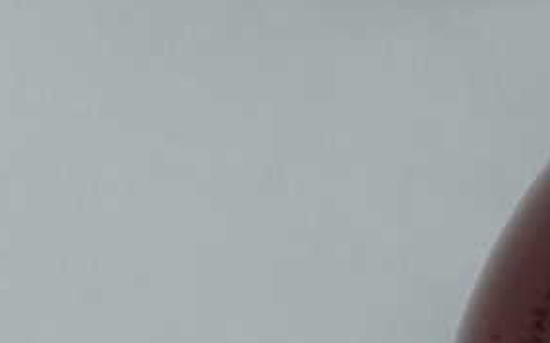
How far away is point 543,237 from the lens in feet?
0.56

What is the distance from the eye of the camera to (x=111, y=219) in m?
0.41

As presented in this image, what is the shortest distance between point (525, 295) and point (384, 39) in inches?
8.94

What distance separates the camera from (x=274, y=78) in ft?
1.29

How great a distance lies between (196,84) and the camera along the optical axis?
1.298 feet

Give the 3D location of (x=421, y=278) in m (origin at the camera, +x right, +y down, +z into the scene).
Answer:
(0.043, 0.031, 0.399)

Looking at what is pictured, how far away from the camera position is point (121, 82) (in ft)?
1.31

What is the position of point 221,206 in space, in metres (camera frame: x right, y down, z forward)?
(-0.016, 0.010, 0.401)

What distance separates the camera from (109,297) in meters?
0.41

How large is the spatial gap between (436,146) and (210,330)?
0.290 ft

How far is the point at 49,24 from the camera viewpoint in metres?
0.40

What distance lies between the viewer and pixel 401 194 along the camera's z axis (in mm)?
395

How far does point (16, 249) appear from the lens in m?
0.41

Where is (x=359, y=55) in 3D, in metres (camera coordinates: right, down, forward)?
(0.024, -0.034, 0.389)
